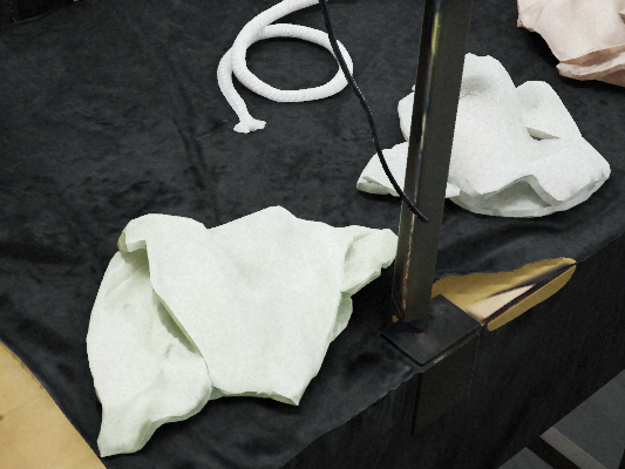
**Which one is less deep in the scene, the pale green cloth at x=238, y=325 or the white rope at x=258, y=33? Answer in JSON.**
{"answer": "pale green cloth"}

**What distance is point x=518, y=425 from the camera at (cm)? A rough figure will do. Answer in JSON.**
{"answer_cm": 106}

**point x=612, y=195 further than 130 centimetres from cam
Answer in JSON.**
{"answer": false}

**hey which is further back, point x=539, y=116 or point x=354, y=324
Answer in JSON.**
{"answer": "point x=539, y=116"}

